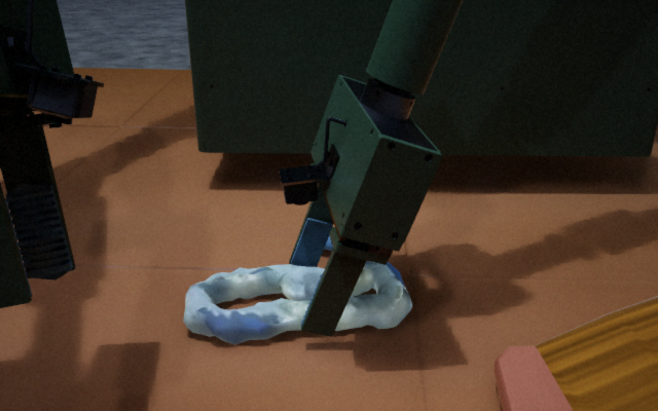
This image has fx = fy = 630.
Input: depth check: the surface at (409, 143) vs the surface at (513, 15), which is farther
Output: The surface at (513, 15).
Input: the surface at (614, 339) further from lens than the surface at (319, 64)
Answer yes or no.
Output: No.
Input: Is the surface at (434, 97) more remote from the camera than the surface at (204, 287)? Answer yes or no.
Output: Yes.
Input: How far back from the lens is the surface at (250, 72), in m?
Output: About 0.668 m.
